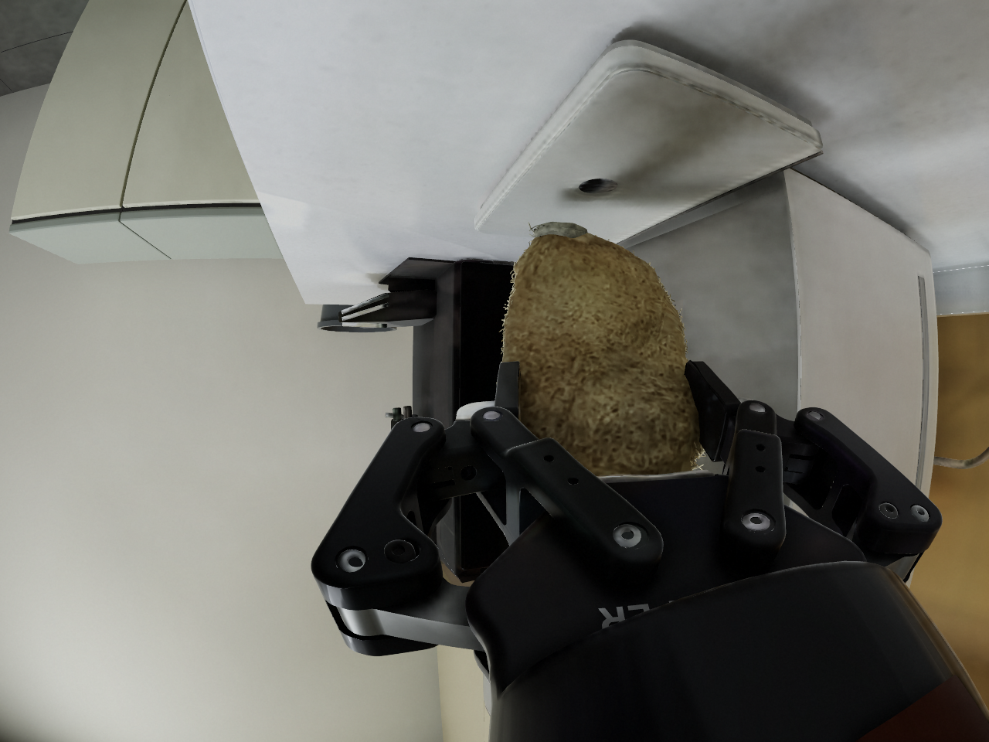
Please estimate how far the rectangular slab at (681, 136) lies ahead of the gripper tips along its pointing axis.
Answer: 1.3 centimeters
Sideways, where's the rectangular slab compared to the fingertips?
(1) right by 2.9 centimeters (2) left by 2.9 centimeters
Answer: 1
What's the vertical misalignment between the gripper heading and the rectangular slab, seen in the wrist cam?
(1) up by 9.3 centimeters (2) down by 9.3 centimeters
Answer: 1
